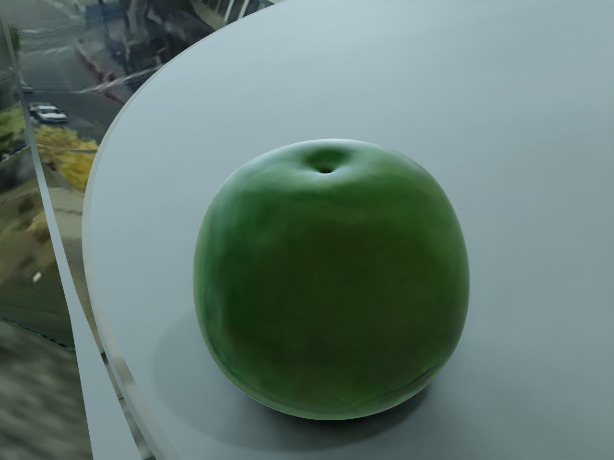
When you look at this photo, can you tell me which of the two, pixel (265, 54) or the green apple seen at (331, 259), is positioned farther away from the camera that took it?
pixel (265, 54)
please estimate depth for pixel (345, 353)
about 208 millimeters
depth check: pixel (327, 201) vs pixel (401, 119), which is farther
pixel (401, 119)
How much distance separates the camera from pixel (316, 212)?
about 209 millimeters
